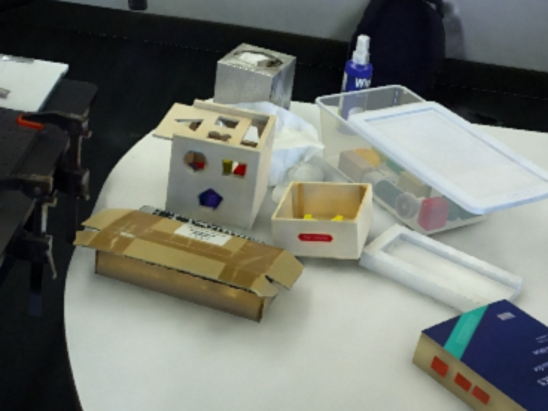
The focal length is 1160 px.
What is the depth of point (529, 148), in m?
2.23
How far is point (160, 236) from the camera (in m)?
1.66
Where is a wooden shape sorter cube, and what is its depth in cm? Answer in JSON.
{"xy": [240, 213], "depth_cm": 181.1}
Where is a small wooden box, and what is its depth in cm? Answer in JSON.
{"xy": [304, 201], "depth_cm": 186.6}
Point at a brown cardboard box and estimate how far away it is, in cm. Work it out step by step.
Location: (142, 262)
Opposite edges: (88, 230), (281, 288)
Size in the image = sqrt((281 - 88)^2 + (288 - 230)^2) = 202 px
Real size: about 28.5 cm
Depth = focal length * real size / size in the image = 1160 * 28.5 / 202 = 163.7 cm
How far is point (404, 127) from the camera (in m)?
1.96
